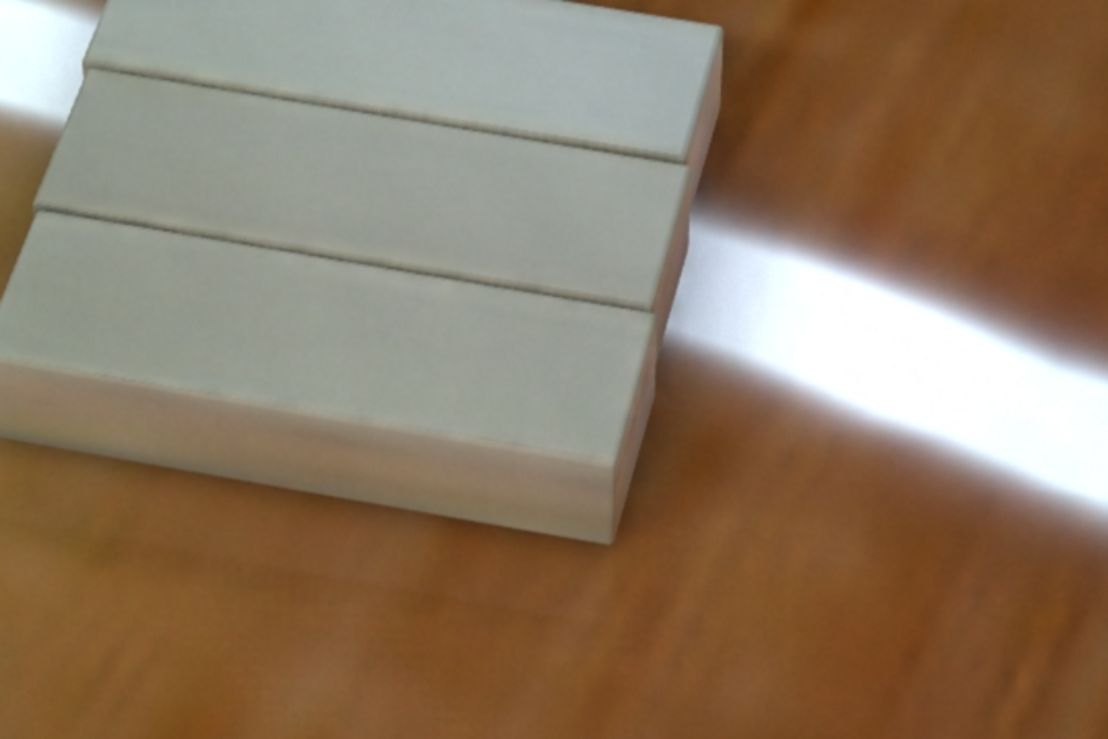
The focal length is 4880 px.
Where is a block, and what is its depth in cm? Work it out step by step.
Position in the image: (539, 232)
Edges: (67, 119), (682, 267)
Span in the image = √((682 - 67)² + (267 - 119)²) = 633 px
Physical span ≈ 7.7 cm
Distance = focal length · physical span / span in the image = 4880 · 7.7 / 633 = 59.4 cm
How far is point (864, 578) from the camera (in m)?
0.557
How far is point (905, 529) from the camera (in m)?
0.562
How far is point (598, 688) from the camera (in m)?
0.547
